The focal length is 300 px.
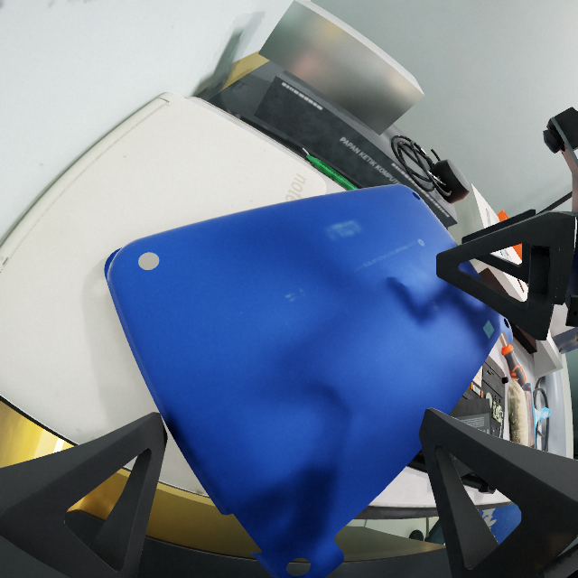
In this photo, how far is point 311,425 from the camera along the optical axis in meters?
0.11

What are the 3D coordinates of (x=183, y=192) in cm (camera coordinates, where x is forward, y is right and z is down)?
(17.2, -6.7, -6.1)

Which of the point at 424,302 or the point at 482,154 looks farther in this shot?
the point at 482,154

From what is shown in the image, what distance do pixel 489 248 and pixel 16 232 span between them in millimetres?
258

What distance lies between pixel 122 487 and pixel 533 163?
0.97 meters

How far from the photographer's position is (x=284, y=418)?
11.1 cm

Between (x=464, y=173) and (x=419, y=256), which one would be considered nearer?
(x=419, y=256)

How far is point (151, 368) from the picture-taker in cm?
10.4

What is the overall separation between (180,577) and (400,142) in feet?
1.68

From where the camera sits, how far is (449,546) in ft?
0.20

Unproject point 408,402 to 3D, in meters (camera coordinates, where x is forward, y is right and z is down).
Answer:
(0.135, 0.061, 0.058)

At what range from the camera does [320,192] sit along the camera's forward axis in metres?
0.24

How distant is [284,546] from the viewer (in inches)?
3.30

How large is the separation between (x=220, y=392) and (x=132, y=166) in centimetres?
15.0

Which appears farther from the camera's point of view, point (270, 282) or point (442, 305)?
point (442, 305)

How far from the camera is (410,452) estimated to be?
0.396ft

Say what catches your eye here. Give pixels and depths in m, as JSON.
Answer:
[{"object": "black cable", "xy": [402, 161], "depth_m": 0.303}, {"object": "grey box", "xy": [391, 90], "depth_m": 0.259}, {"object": "paint brush", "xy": [523, 401], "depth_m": 0.345}, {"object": "blue bottom cover", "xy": [275, 441], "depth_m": 0.105}]

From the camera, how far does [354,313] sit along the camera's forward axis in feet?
0.49
